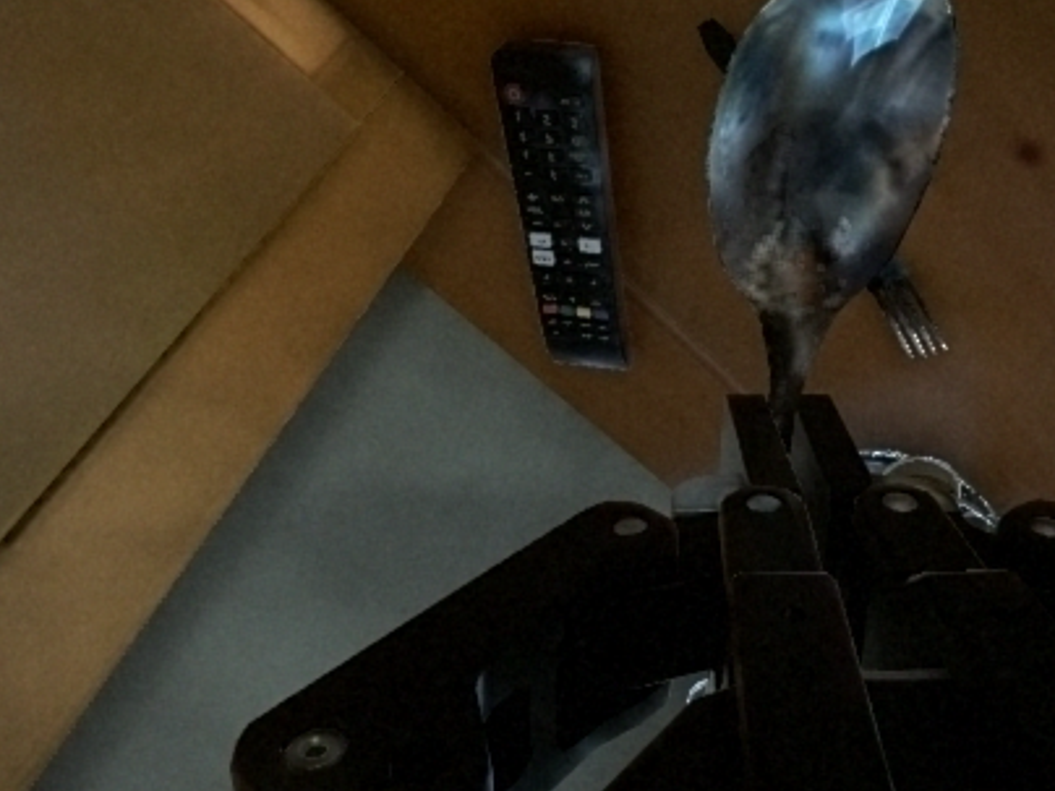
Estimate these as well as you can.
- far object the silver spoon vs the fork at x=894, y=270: The fork
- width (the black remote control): 4.6cm
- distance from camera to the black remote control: 39.8cm
